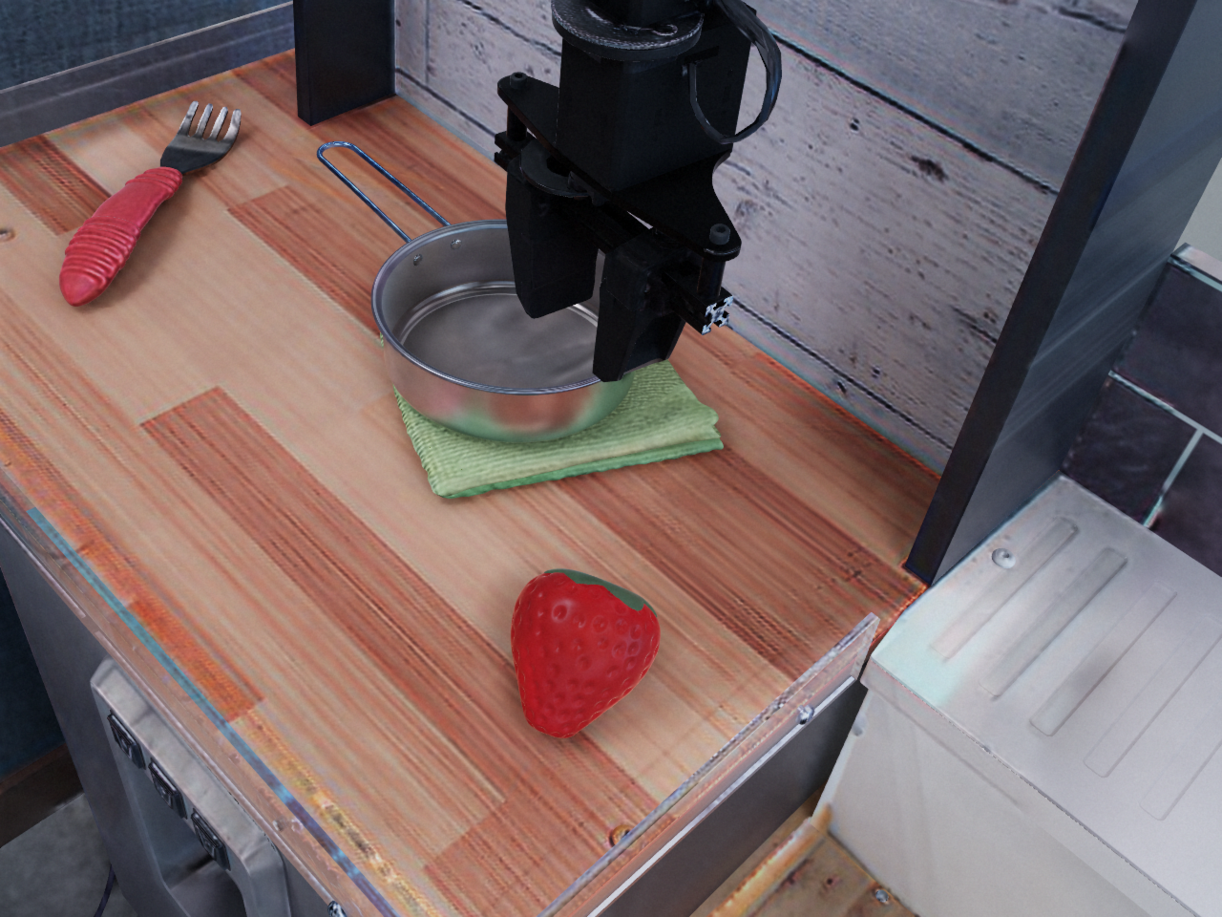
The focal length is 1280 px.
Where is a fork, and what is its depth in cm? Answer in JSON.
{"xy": [85, 272], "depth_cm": 46.0}
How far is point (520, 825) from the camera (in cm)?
34.3
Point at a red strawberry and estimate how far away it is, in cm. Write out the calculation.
Position in the image: (573, 633)
Opposite edges: (546, 734), (604, 579)
Apparent size = √((604 − 546)² + (734 − 579)²) = 165 px
True size ≈ 4.5 cm
Depth = focal length × true size ÷ apparent size = 1280 × 4.5 ÷ 165 = 34.9 cm
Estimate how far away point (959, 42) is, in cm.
36.6
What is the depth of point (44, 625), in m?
0.576
